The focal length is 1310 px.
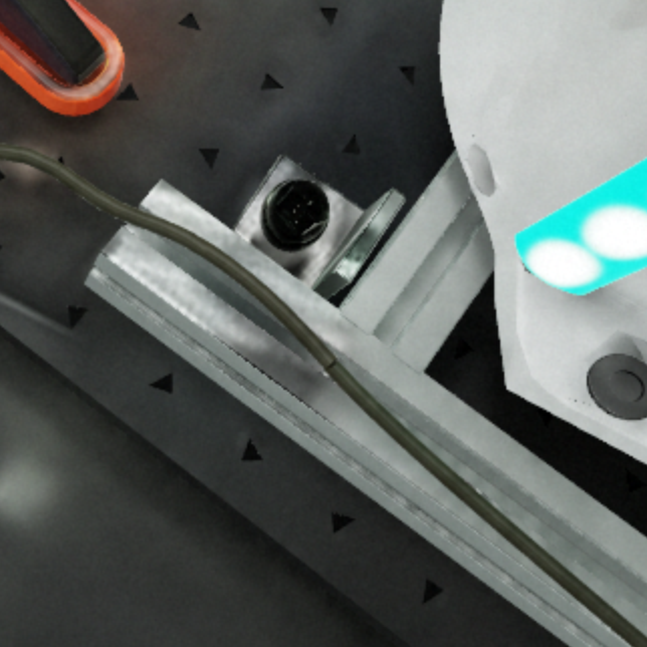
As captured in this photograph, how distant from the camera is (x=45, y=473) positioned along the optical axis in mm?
299

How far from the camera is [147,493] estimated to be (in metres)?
0.303

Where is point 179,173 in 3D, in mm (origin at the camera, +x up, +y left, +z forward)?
(36, 34, 312)

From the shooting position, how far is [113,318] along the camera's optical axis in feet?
0.985

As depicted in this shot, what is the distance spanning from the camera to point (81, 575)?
11.64 inches

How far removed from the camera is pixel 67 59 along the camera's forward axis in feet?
0.970

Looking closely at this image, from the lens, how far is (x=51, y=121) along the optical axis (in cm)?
30.8

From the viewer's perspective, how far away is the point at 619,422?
265mm

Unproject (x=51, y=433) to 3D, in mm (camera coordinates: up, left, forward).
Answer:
(-25, 63, 302)

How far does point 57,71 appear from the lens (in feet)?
0.990

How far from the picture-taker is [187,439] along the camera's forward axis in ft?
0.974

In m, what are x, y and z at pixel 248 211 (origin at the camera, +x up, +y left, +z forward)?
(0.026, 0.018, 0.306)
